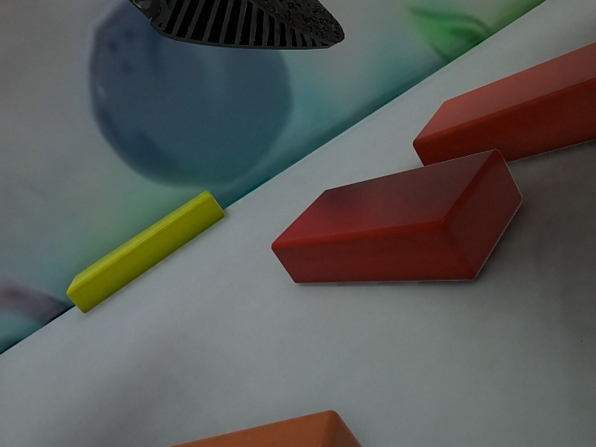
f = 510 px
What's the z-distance of the dark red short block @ column 466, row 208 from the camera in mm? Leave out the unit.
104
Work out how far the long yellow block @ column 120, row 259 is from the dark red short block @ column 466, row 208. I need it in mm. Leave out the unit.
208
Find the depth of the long yellow block @ column 120, row 259. I need it in mm. Leave out the unit.
266
Looking at this photo, what's the depth of the spot at pixel column 443, row 441 in mm? Leave out the unit.
76
Let me check the distance from the spot at pixel column 353, row 337 to the spot at pixel column 149, row 294. I need it in mm. Leave out the unit.
145
Estimate the true distance between the spot at pixel column 443, row 441 and the spot at pixel column 587, row 278. I need it in mm. Leave out the unit.
38
Identify the one closer to the camera: the spot at pixel column 149, row 294 or the spot at pixel column 353, row 337.
spot at pixel column 353, row 337
What's nearer the camera in this picture, the spot at pixel column 393, row 192 or the spot at pixel column 587, row 278?
spot at pixel column 587, row 278
